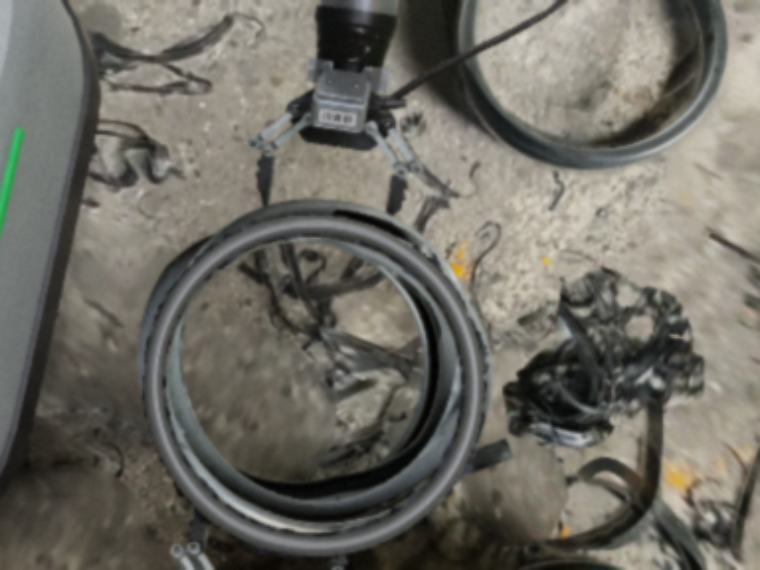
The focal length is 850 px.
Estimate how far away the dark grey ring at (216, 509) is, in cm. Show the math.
True span ≈ 25.0 cm
Opposite edges: (297, 556), (332, 215)
Span in the image = √((332 − 297)² + (556 − 215)²) = 343 px
Distance = focal length × true span / span in the image = 850 × 25.0 / 343 = 62.0 cm
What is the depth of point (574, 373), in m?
0.803
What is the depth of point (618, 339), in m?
0.809
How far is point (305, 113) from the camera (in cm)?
70.6
